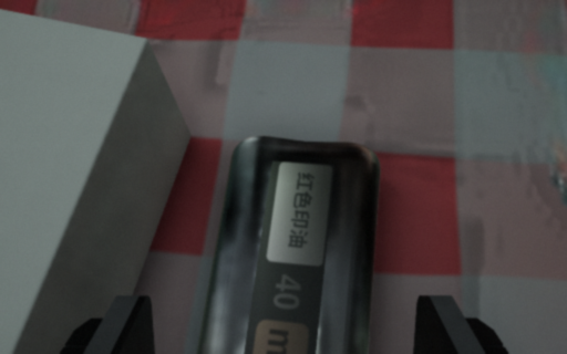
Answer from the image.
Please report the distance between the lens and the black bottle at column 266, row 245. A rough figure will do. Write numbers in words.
seventeen centimetres
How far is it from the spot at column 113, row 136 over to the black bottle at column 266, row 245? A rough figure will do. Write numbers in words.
five centimetres
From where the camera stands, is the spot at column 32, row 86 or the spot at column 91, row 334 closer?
the spot at column 91, row 334
